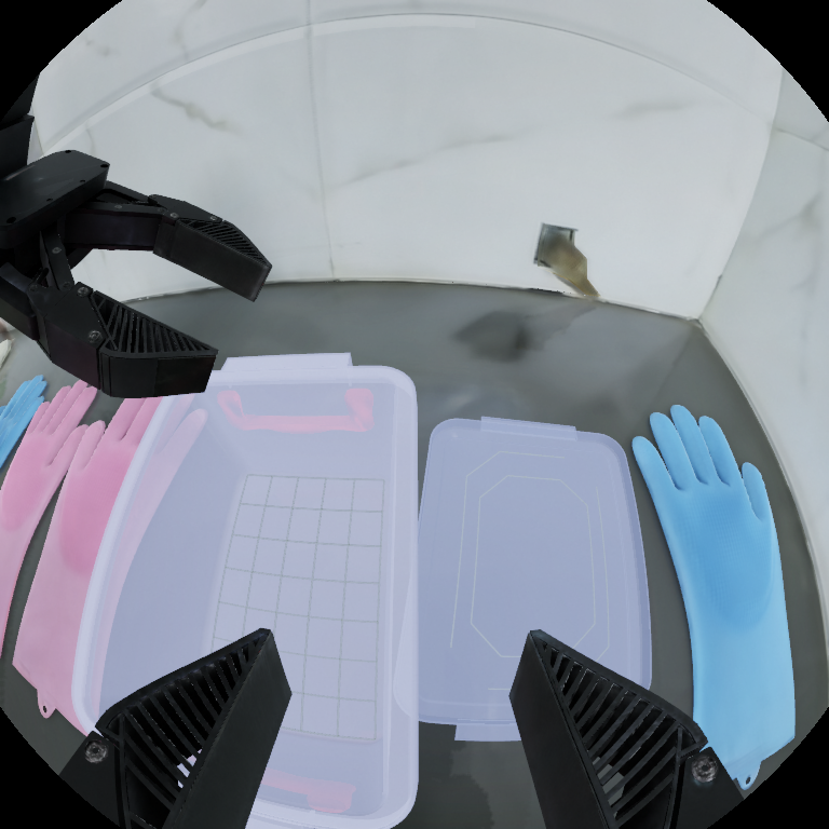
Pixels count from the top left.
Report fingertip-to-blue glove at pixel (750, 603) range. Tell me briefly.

The blue glove at pixel (750, 603) is 26.4 cm away.

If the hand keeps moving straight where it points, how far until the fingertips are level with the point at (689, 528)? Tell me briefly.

Close to 10.5 cm.

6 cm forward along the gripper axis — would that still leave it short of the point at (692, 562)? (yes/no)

yes

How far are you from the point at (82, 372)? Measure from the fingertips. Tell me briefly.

That's about 15.0 cm.

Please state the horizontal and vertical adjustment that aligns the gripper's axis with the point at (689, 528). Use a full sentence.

It's 19.7 cm to the right and 3.4 cm down in the gripper's frame.

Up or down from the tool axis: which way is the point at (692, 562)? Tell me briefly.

It's down.

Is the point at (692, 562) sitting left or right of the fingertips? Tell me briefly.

Hmm, right.

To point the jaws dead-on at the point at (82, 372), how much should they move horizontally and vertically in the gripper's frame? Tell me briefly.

It's 12.6 cm to the left and 7.4 cm up.

